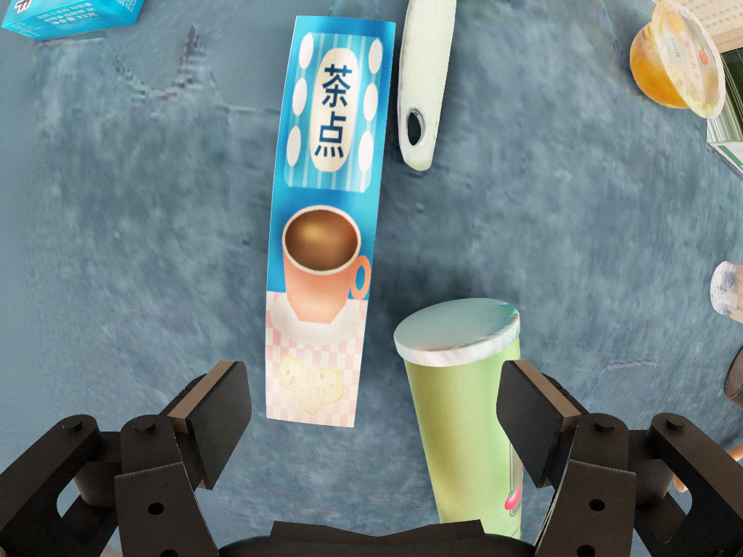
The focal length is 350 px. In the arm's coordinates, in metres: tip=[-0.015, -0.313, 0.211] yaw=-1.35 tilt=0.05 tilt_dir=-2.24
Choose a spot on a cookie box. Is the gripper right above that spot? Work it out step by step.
Cookie box: at (355, 80)
Where the gripper would land: (367, 291)
Error right in the picture ≈ -0.007 m
Error up in the picture ≈ 0.117 m
Picture right, in the arm's axes = (cos(yaw), sin(yaw)) = (cos(-1.35), sin(-1.35)) = (0.219, -0.976)
Picture up, in the arm's axes = (-sin(yaw), cos(yaw)) = (0.976, 0.219)
Move = error right × picture right + error up × picture up = -0.007 × (0.219, -0.976) + 0.117 × (0.976, 0.219) = (0.113, 0.032) m
Target = tip + move = (-0.015, -0.313) + (0.113, 0.032) = (0.098, -0.281) m
Length of the move = √(0.113² + 0.032²) = 0.117 m
Lined up (within 0.02 m)? 0.117 ≥ 0.02, so no
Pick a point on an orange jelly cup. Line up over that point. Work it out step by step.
Orange jelly cup: at (675, 64)
Where the gripper would land: (367, 291)
Error right in the picture ≈ 0.202 m
Error up in the picture ≈ 0.166 m
Picture right, in the arm's axes = (cos(yaw), sin(yaw)) = (cos(-1.35), sin(-1.35)) = (0.219, -0.976)
Picture up, in the arm's axes = (-sin(yaw), cos(yaw)) = (0.976, 0.219)
Move = error right × picture right + error up × picture up = 0.202 × (0.219, -0.976) + 0.166 × (0.976, 0.219) = (0.206, -0.161) m
Target = tip + move = (-0.015, -0.313) + (0.206, -0.161) = (0.191, -0.474) m
Length of the move = √(0.206² + (-0.161)²) = 0.261 m
Lined up already (within 0.02 m)? 0.261 ≥ 0.02, so no
